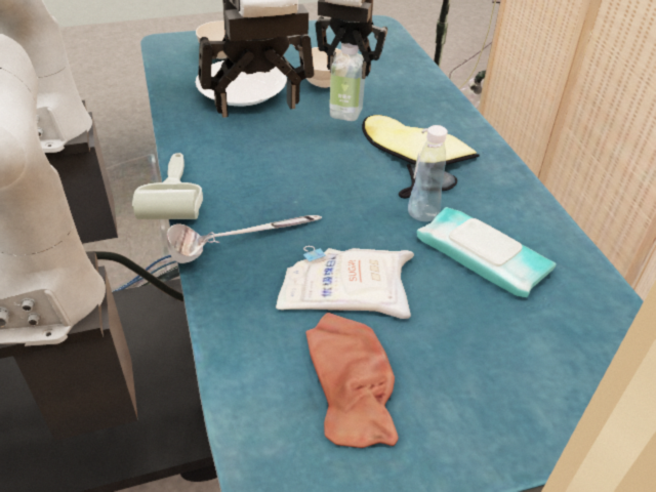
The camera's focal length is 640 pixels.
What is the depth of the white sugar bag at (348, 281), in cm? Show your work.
Physical size ≈ 18.9 cm
Edges: (285, 278), (402, 284)
Size in pixels = √((402 − 285)² + (284 − 278)²) = 117 px
Depth = focal length × physical size ÷ size in pixels = 640 × 18.9 ÷ 117 = 103.4 cm
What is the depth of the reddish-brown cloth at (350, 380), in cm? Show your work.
Physical size ≈ 10.2 cm
Edges: (322, 386), (393, 373)
Size in pixels = √((393 − 322)² + (386 − 373)²) = 72 px
Depth = focal length × physical size ÷ size in pixels = 640 × 10.2 ÷ 72 = 90.7 cm
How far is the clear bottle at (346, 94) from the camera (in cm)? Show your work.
Physical size ≈ 13.4 cm
Edges: (345, 119), (349, 54)
Size in pixels = √((349 − 345)² + (119 − 54)²) = 65 px
Depth = focal length × physical size ÷ size in pixels = 640 × 13.4 ÷ 65 = 131.9 cm
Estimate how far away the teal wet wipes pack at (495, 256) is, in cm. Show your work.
Physical size ≈ 20.9 cm
Edges: (432, 221), (539, 281)
Size in pixels = √((539 − 432)² + (281 − 221)²) = 123 px
Depth = focal length × physical size ÷ size in pixels = 640 × 20.9 ÷ 123 = 108.7 cm
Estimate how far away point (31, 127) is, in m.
0.730
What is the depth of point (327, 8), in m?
1.122
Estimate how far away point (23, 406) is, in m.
1.401
